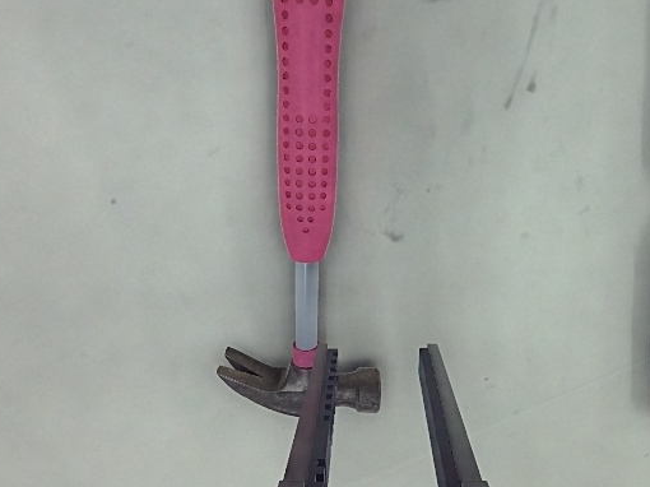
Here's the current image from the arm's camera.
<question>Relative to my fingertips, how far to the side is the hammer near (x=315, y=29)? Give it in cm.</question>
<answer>Left: 2.0 cm</answer>
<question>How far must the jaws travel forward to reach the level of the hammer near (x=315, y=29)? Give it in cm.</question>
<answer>2.1 cm</answer>
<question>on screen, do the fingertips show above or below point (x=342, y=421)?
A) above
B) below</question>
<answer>A</answer>
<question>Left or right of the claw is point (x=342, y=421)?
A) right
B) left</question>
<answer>B</answer>
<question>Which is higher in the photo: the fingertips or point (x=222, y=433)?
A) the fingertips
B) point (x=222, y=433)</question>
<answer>A</answer>
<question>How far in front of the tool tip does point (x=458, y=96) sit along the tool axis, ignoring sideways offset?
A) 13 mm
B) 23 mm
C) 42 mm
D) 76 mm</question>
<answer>C</answer>
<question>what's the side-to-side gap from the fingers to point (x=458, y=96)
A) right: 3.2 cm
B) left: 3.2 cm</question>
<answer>A</answer>
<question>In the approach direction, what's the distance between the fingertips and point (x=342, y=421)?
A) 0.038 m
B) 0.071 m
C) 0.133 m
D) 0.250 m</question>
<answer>A</answer>
